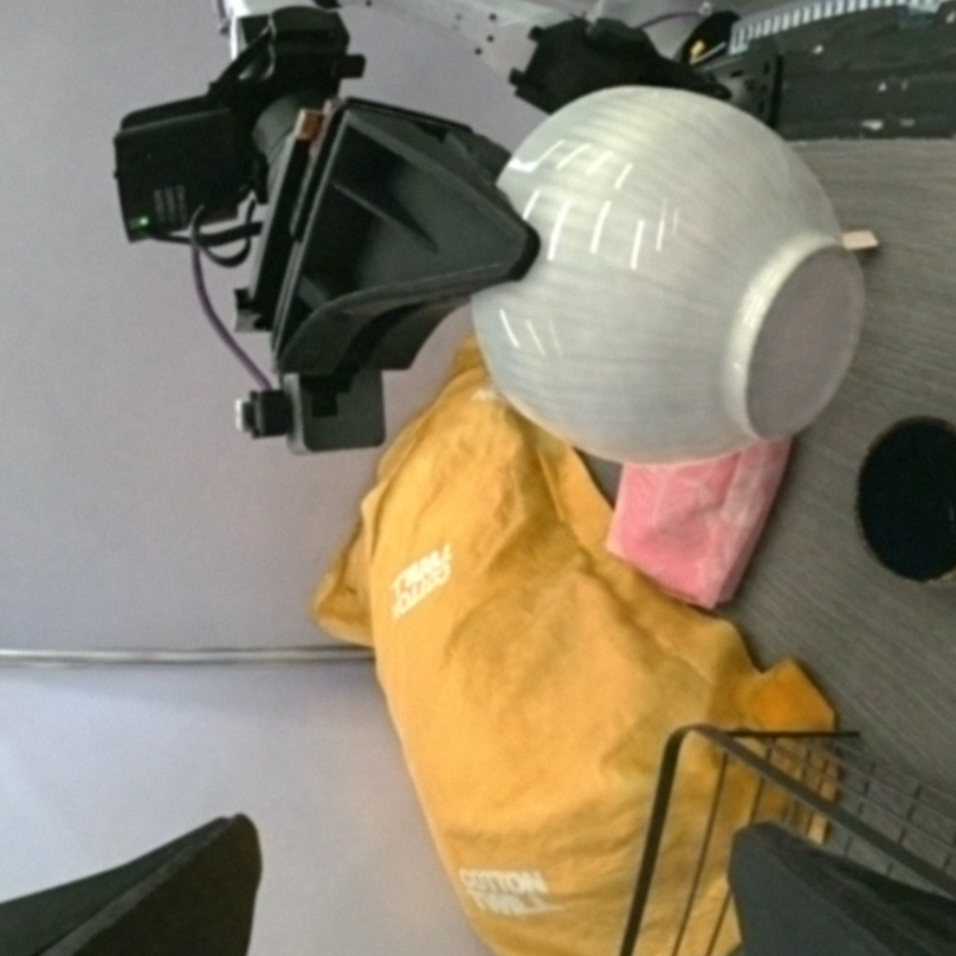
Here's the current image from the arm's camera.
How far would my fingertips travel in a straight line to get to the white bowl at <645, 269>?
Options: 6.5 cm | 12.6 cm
12.6 cm
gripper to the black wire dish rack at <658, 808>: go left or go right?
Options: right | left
right
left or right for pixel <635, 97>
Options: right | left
right
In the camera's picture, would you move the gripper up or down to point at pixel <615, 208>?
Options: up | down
up
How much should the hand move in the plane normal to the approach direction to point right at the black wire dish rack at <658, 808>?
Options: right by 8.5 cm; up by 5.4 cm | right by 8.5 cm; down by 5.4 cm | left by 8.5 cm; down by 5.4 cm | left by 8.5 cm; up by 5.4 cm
right by 8.5 cm; down by 5.4 cm
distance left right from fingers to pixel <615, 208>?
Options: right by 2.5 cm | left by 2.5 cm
right by 2.5 cm
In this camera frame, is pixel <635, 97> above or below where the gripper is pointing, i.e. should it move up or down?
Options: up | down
up
